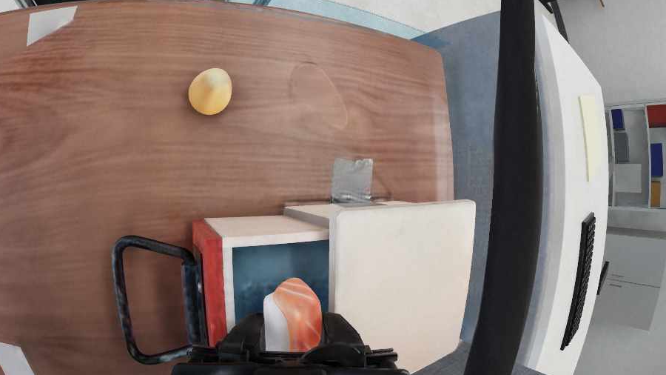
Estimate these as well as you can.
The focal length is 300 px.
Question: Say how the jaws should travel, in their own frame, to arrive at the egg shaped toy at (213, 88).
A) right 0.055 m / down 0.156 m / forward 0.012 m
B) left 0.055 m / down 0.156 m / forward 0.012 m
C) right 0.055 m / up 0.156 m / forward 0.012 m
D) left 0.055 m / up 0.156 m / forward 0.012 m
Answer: D

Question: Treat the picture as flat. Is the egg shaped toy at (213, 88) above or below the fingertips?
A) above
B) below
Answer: A

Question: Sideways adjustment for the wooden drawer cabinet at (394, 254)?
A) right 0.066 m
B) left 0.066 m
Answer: A

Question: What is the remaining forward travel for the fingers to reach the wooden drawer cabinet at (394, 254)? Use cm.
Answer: 1.8 cm

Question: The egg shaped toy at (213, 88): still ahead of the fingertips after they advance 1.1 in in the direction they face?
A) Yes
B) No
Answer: B

